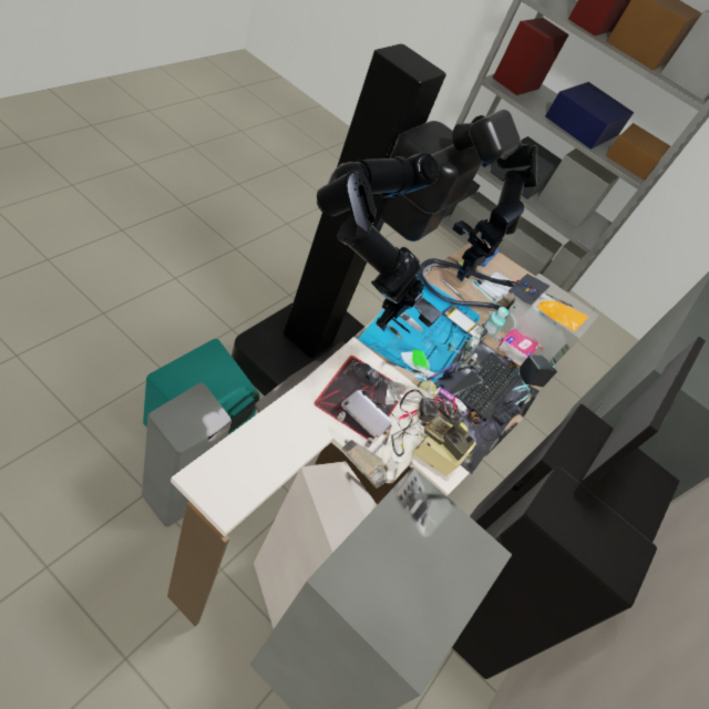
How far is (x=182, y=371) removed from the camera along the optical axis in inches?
88.80

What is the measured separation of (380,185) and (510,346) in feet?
2.923

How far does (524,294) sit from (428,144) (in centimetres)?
66.7

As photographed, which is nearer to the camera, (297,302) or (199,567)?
(199,567)

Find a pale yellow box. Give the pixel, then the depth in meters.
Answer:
(445, 458), 1.730 meters

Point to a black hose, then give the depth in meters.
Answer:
(452,266), 2.378 meters

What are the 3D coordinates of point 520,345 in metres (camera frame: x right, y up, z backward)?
(0.590, 0.034, -2.167)

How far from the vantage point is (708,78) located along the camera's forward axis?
2617 millimetres

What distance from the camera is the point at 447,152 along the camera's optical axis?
69.14 inches

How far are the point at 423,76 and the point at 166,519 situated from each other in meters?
1.667

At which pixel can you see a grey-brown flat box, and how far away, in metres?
(377, 474), 1.708 metres

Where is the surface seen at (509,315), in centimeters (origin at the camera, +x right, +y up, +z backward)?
(56.3, 14.3, -221.3)

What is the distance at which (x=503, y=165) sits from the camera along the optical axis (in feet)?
7.254

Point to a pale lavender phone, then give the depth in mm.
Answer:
(371, 420), 1775 mm

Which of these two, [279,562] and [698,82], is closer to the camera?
[279,562]

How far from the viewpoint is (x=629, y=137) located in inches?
116.86

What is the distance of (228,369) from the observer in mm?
2325

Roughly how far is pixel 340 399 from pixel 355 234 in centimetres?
59.2

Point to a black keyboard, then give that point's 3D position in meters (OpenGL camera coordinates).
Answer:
(492, 384), at (0.467, -0.103, -2.059)

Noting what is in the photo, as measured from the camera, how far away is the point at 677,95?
2669 mm

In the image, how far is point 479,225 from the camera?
211.3 cm

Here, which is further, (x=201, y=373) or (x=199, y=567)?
(x=201, y=373)
